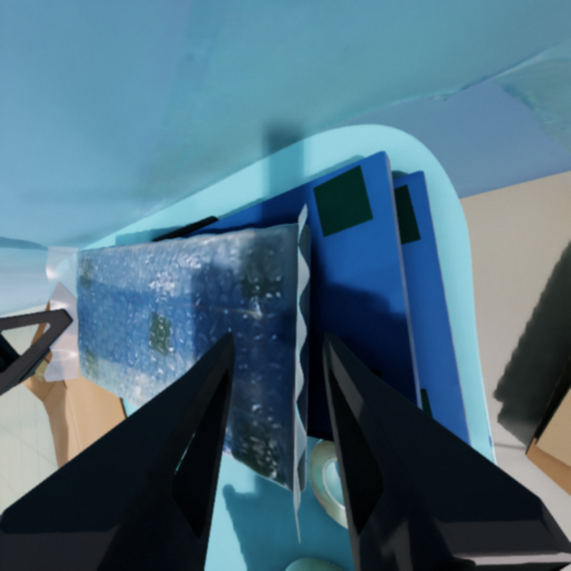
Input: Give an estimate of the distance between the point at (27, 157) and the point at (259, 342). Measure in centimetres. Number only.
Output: 19.0
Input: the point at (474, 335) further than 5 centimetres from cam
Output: yes
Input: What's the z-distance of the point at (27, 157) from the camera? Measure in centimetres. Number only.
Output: 16.1
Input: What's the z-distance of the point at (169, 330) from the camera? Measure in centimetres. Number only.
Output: 16.3
